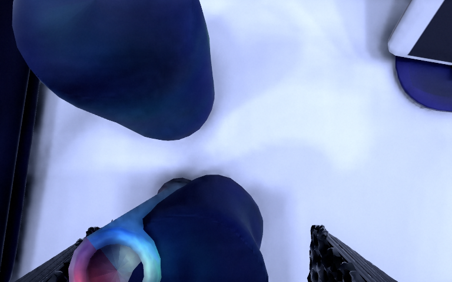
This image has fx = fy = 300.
> What's the left-right and up-down distance between where the gripper is pointing and pixel (315, 53)?
right 56mm, up 43mm
> How would the gripper need to translate, in its own coordinates, for its tips to touch pixel (372, 63)?
right 88mm, up 38mm, forward 97mm
> Robot, how far are your fingertips from pixel (430, 167)?
138mm
> Pixel (315, 53): still ahead of the fingertips after they advance 230mm in the direction they face?
no
